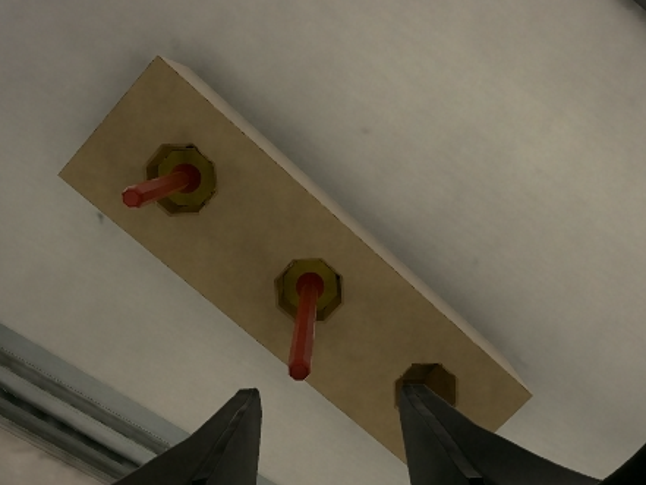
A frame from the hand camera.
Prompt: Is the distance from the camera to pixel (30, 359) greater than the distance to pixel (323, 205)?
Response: Yes.

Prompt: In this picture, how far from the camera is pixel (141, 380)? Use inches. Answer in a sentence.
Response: The depth at pixel (141, 380) is 10.9 inches.

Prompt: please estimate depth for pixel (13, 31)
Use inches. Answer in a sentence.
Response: The estimated depth of pixel (13, 31) from the camera is 9.7 inches.

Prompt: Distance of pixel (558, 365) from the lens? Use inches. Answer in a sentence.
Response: Measured from the camera, pixel (558, 365) is 10.7 inches away.

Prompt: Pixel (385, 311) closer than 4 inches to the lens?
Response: No.

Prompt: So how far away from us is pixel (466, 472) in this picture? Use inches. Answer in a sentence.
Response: Pixel (466, 472) sits 3.3 inches from the camera.

